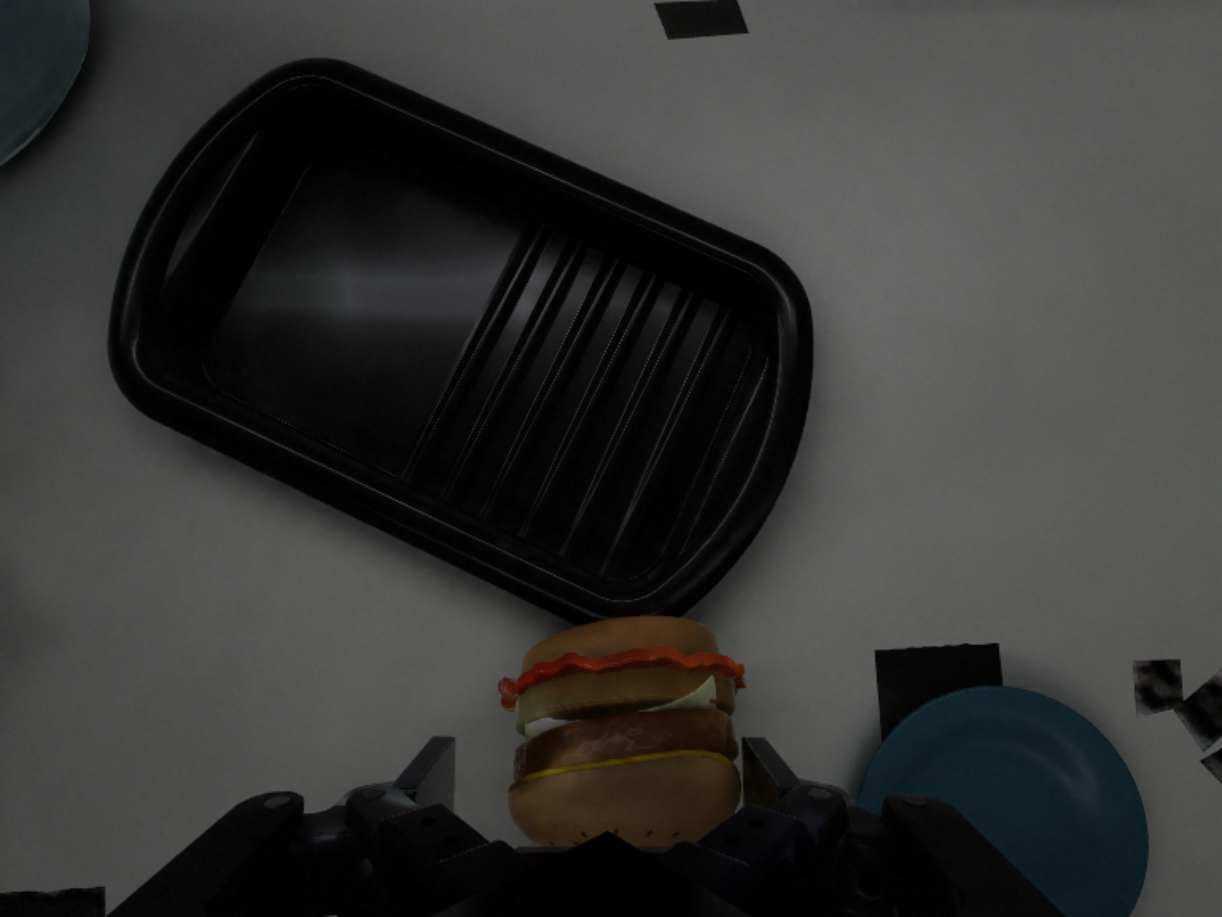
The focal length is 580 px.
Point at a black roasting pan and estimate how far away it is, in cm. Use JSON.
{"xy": [603, 381], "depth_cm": 23.4}
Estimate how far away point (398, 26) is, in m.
0.257
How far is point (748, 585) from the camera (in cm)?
22.7
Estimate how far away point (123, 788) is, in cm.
22.0
